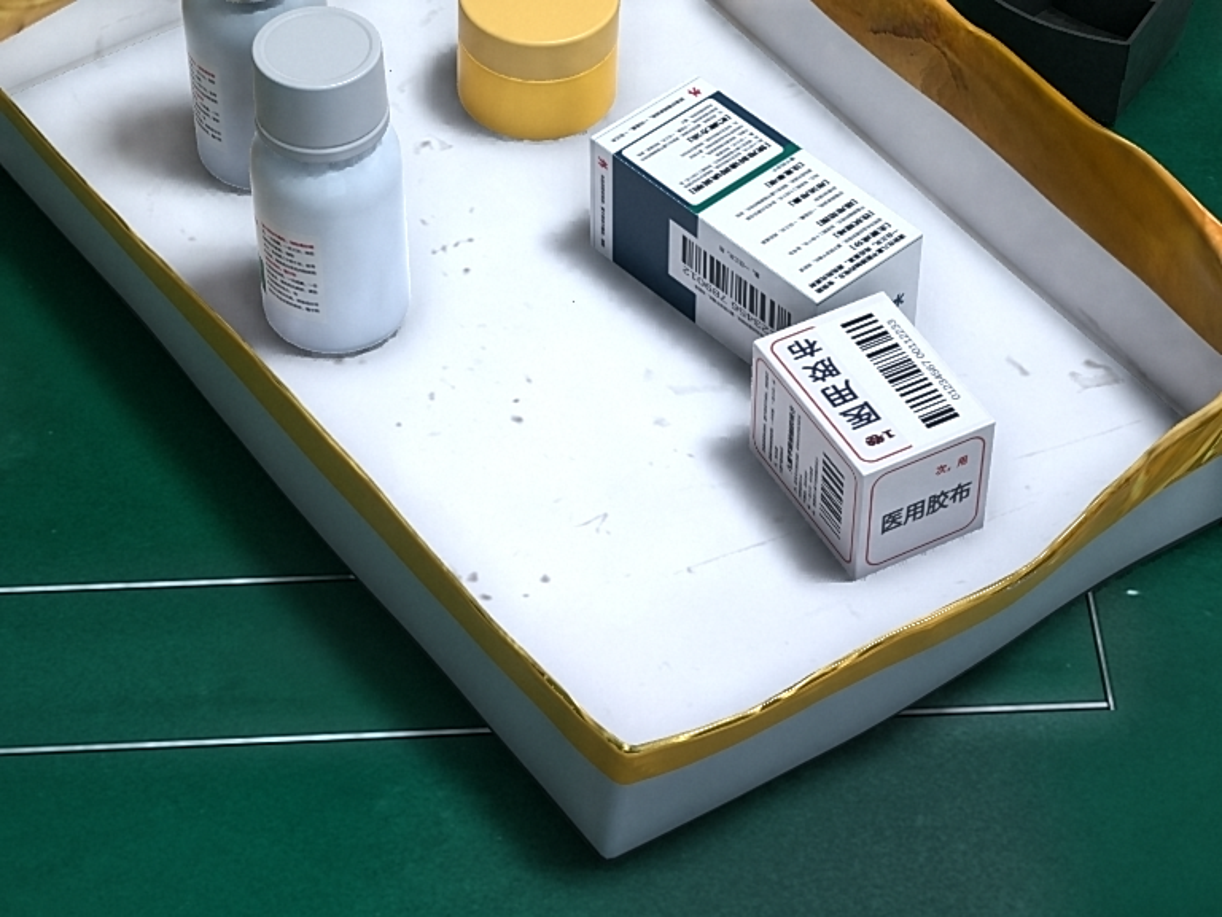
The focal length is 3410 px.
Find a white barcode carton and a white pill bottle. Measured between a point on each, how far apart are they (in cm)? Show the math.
White barcode carton: at (860, 467), depth ≈ 72.9 cm
White pill bottle: at (311, 261), depth ≈ 77.8 cm
Gap across the image ≈ 13.0 cm
Depth gap = 77.8 - 72.9 = 4.9 cm
Straight-line distance = √(gap across the image² + depth gap²) = √(13.0² + 4.9²) = 13.9 cm
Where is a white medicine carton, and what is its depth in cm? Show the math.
Location: (712, 244)
Edges: (691, 319), (807, 152)
Span in the image = √((807 - 691)² + (319 - 152)²) = 203 px
Physical span ≈ 4.8 cm
Depth = focal length · physical span / span in the image = 3410 · 4.8 / 203 = 80.6 cm
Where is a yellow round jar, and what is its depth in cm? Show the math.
Location: (506, 115)
Edges: (458, 87), (617, 88)
Span in the image = √((617 - 458)² + (88 - 87)²) = 159 px
Physical span ≈ 4.0 cm
Depth = focal length · physical span / span in the image = 3410 · 4.0 / 159 = 85.8 cm
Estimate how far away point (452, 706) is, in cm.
73.2
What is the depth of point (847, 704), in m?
0.705
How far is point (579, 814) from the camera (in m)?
0.700
